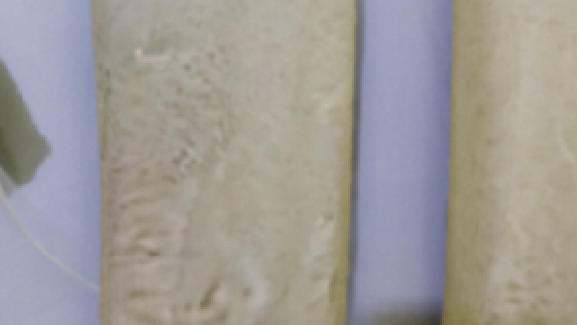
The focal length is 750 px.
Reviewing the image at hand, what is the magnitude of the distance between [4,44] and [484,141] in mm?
125

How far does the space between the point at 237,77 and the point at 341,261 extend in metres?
0.048

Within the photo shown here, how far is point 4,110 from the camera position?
7.67 inches

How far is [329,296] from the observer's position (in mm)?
167

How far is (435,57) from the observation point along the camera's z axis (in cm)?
20.9

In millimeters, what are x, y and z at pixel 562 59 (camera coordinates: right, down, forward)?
(57, -22, 166)

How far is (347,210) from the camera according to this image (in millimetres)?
177

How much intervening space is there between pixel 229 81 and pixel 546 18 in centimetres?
6.9

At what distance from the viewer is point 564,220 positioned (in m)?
0.166

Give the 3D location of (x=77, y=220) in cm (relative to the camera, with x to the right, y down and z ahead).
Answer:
(-5.7, 1.6, 19.8)

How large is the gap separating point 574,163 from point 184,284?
0.280 feet

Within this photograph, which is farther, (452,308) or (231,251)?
(452,308)

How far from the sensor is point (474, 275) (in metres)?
0.180

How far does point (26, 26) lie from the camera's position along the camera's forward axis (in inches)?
7.70

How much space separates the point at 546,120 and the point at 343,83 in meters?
0.043

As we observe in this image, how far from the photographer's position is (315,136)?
6.62 inches

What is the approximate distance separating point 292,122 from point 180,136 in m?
0.025

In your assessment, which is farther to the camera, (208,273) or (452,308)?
(452,308)

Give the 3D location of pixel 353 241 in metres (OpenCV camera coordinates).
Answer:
(0.017, 0.021, 0.207)

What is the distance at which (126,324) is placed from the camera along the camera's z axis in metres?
0.161
